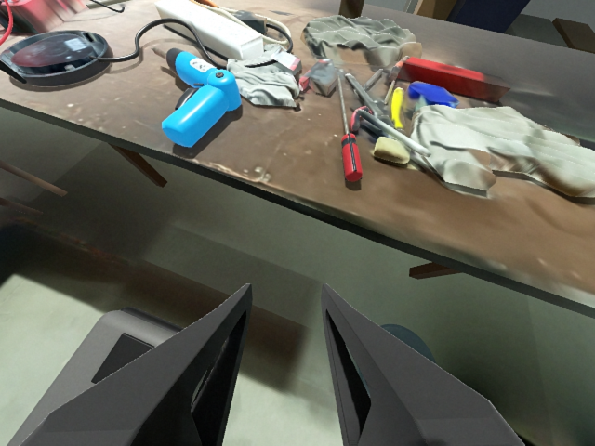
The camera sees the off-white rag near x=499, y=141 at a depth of 25cm.
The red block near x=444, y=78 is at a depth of 33cm.
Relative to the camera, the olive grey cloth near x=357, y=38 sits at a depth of 36cm.
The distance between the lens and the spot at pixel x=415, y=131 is 26cm.
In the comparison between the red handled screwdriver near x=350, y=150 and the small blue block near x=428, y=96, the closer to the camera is the red handled screwdriver.
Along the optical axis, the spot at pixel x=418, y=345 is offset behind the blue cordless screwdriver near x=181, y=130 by 56cm.
